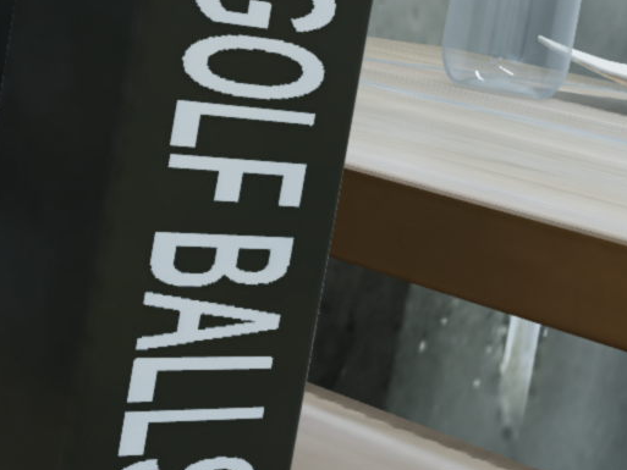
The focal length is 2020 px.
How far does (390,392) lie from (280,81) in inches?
46.45

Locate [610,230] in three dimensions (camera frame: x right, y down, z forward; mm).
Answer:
(68, -1, 462)

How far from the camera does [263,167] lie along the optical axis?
325 millimetres

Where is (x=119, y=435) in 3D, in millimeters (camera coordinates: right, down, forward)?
(-30, 31, 318)

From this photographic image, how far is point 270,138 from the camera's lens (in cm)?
32.5

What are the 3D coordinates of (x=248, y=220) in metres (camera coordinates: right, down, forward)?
(-0.010, -0.002, 0.326)

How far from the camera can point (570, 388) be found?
5.403 ft

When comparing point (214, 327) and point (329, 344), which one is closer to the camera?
point (214, 327)

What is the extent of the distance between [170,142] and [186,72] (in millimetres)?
11

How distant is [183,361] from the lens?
0.32 metres

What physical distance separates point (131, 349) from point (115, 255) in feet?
0.05

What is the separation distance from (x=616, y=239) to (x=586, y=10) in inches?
44.45

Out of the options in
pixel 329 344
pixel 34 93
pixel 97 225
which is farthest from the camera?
pixel 329 344

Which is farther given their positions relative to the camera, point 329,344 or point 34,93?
point 329,344

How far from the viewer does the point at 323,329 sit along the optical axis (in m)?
1.43

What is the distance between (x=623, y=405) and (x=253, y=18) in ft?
4.68

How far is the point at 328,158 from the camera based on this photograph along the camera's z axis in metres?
0.33

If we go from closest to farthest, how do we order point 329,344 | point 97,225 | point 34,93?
point 97,225, point 34,93, point 329,344

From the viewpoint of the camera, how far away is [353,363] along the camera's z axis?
4.786ft

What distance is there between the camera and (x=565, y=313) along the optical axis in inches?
18.12

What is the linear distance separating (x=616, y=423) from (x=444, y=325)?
258mm

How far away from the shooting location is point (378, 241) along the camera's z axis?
0.50 m
